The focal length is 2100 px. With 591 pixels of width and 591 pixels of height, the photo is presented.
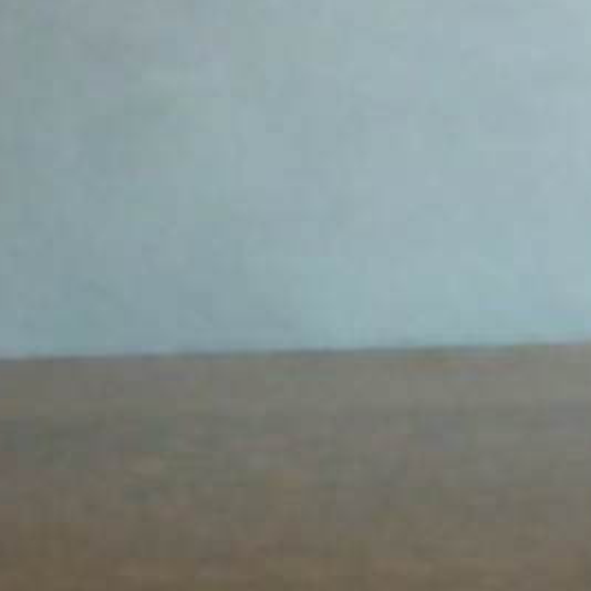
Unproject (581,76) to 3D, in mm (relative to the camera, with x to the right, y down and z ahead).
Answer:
(83, -63, 614)

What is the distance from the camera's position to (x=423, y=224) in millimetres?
617

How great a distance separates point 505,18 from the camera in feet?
2.012

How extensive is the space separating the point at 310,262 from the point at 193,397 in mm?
121

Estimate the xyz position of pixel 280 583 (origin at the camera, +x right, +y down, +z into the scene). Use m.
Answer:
(-0.002, 0.039, 0.284)

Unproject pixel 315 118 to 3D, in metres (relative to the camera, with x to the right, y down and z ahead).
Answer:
(0.006, -0.052, 0.615)

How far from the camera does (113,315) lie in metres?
0.619

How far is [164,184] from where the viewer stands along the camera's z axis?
2.021 feet

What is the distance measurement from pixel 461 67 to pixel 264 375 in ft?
0.397

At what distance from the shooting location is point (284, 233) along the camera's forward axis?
0.617 m

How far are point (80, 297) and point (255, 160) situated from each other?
2.58 inches

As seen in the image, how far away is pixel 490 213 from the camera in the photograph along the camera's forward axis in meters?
0.617

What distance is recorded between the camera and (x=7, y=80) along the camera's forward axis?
614 mm

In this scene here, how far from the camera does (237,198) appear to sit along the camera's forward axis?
2.022ft

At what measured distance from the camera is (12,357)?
0.619 metres

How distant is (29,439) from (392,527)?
0.439ft
